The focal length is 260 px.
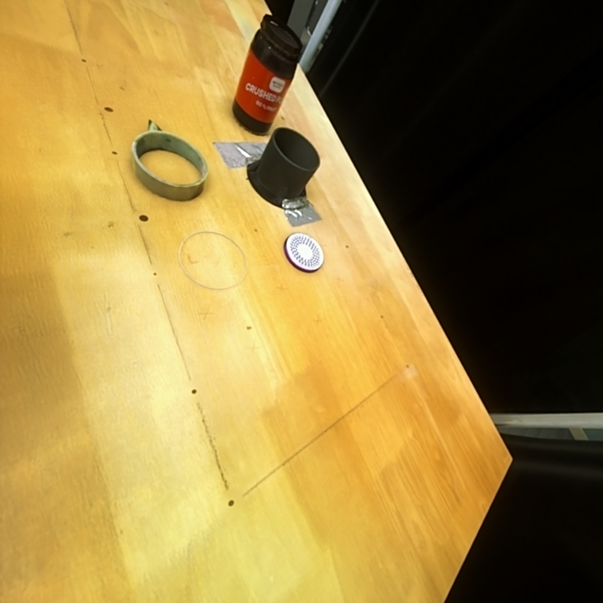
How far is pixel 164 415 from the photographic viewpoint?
228 mm

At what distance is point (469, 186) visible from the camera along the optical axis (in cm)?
68.0

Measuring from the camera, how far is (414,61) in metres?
0.65

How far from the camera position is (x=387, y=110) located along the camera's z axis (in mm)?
727

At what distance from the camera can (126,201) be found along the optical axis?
0.28 m

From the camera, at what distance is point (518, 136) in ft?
1.96

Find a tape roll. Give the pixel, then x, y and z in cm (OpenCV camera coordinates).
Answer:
(182,193), at (-14.3, -12.9, 30.9)

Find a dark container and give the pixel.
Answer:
(270, 52)

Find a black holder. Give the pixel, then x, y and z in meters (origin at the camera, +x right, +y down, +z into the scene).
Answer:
(294, 166), at (-0.010, -0.186, 0.354)

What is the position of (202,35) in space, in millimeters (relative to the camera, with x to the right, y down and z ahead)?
(-182, -490, 476)

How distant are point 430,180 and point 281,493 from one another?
71.5cm

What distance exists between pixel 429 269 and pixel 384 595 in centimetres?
70.0

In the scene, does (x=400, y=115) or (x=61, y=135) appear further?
(x=400, y=115)

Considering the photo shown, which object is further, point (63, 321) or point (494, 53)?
point (494, 53)

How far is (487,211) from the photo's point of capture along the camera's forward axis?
630 mm

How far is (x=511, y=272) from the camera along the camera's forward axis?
1.984 ft

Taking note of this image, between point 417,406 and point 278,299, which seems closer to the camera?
point 278,299

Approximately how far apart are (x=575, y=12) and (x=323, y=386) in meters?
0.73

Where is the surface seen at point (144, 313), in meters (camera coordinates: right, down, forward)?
(-0.152, 0.012, 0.251)

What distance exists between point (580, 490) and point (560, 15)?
2.499 ft
